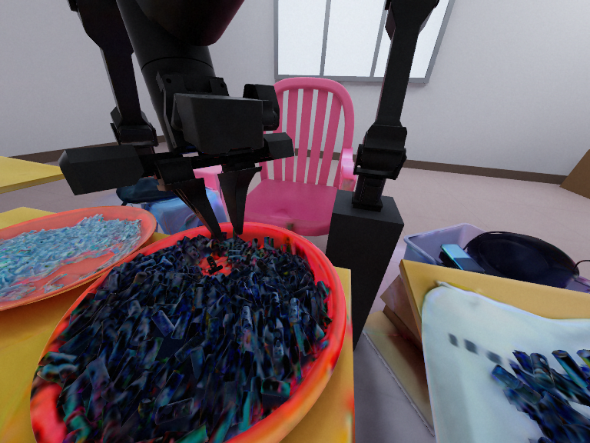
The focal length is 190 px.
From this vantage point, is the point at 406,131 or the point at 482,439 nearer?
the point at 482,439

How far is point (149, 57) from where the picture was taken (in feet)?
0.466

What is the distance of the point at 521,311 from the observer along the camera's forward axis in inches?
8.45

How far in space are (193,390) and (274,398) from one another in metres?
0.054

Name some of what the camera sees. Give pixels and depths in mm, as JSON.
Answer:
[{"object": "pink plastic armchair", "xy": [310, 209], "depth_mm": 785}, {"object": "red round tray", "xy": [320, 371], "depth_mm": 133}]

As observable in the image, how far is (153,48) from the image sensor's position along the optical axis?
140mm

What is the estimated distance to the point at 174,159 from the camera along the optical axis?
15.3 cm

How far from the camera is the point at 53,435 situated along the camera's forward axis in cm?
10.2

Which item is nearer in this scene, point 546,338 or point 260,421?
point 260,421

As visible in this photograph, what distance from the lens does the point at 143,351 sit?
135mm

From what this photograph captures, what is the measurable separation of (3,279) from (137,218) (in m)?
0.137

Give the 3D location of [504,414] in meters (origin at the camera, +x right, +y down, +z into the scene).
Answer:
(0.151, 0.139, 0.140)

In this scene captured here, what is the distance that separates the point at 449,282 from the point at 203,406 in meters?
0.284

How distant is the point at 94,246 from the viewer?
259 millimetres

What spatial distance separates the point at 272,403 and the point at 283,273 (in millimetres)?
117

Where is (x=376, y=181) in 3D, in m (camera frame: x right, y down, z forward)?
(0.164, -0.079, 0.387)

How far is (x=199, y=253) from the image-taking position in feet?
0.848

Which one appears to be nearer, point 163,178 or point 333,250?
point 163,178
